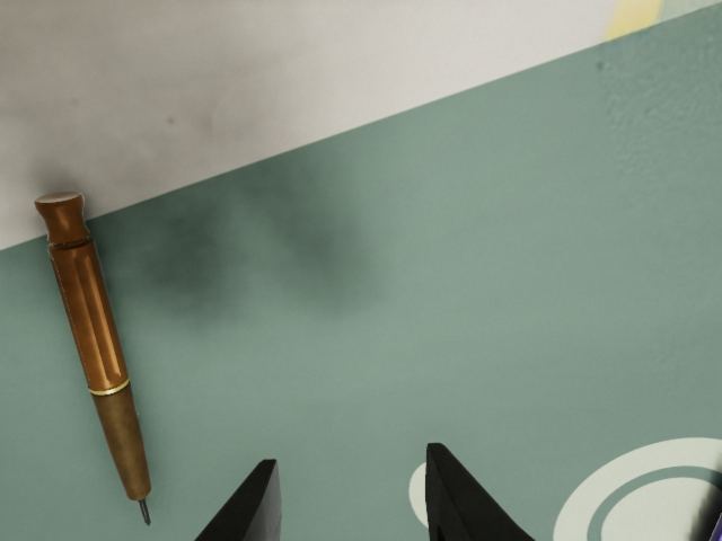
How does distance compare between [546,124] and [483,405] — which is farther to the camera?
[483,405]

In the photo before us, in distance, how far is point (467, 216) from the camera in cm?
12.4

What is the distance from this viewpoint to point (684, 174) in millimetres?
121

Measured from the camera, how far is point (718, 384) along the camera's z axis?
0.146 metres

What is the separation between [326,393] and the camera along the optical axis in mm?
143

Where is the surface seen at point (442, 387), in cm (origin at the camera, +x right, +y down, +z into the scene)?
(2.2, 3.1, 14.3)

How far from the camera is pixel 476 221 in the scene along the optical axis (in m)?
0.124

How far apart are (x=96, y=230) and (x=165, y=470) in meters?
0.073

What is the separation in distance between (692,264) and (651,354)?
0.087ft

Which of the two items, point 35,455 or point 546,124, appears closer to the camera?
point 546,124

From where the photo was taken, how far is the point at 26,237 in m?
0.122

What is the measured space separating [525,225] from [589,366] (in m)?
0.046

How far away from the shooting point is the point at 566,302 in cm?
13.4

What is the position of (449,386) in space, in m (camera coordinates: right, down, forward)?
(0.024, 0.031, 0.143)

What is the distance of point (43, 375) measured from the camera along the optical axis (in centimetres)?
13.7

